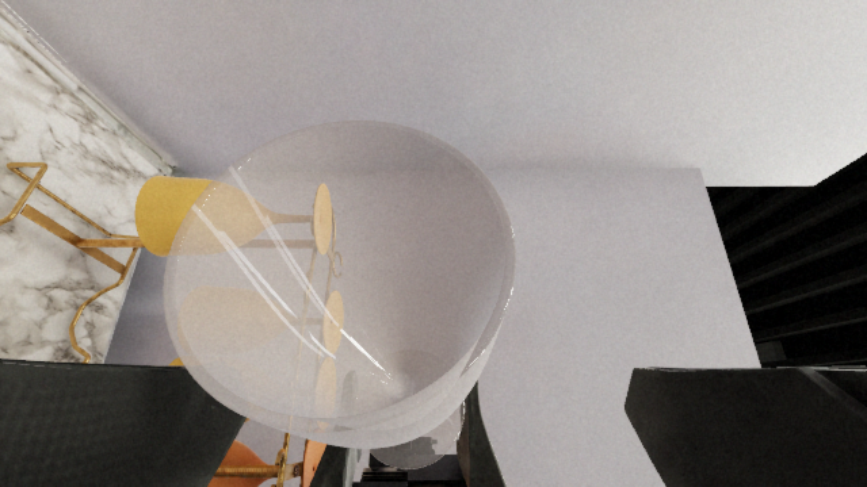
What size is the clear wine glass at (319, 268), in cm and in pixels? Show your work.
Physical span ≈ 5.3 cm
Endpoints: (183, 220), (498, 333)
Apparent span = √((498 − 183)² + (333 − 220)²) = 335 px
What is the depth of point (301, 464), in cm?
36.8
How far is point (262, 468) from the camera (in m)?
0.343
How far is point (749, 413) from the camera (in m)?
0.051
